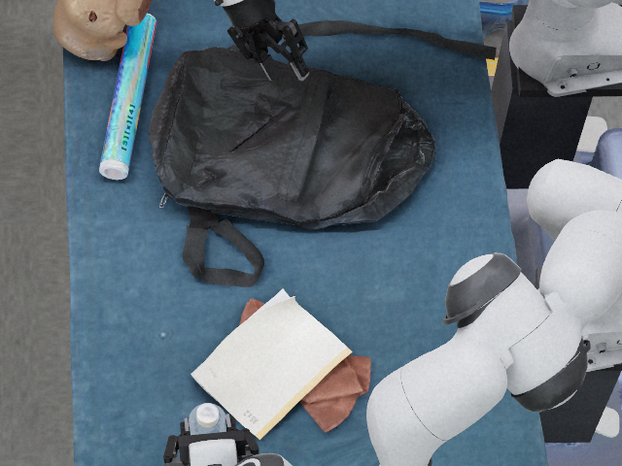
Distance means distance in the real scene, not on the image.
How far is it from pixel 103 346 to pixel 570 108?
912 mm

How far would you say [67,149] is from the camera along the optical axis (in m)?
3.15

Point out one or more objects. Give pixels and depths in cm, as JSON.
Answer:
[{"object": "shiny blue cylinder", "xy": [115, 168], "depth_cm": 308.9}, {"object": "white paper", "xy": [259, 350], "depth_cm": 296.2}, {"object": "black bag", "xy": [246, 165], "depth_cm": 307.9}, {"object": "reddish cloth", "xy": [333, 401], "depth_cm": 295.2}]

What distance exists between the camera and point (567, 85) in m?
3.21

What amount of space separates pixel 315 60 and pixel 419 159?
0.27 metres

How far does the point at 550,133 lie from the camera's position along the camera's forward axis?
3.36m

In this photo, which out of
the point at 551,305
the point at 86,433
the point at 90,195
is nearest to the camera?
the point at 551,305

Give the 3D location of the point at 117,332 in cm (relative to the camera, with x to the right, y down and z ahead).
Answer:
(-30.3, 15.6, 300.1)

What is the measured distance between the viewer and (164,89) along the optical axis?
10.346ft

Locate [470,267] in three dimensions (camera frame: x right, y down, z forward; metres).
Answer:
(0.204, 0.044, 2.454)

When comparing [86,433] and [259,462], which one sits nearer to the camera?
[259,462]

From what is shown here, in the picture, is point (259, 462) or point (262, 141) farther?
point (262, 141)

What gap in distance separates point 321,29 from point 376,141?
0.27 meters

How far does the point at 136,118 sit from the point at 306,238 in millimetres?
344

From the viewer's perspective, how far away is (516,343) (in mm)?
2433

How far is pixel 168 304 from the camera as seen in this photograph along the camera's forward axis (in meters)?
3.03

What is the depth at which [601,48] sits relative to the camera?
10.349 feet

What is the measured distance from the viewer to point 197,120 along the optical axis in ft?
10.26
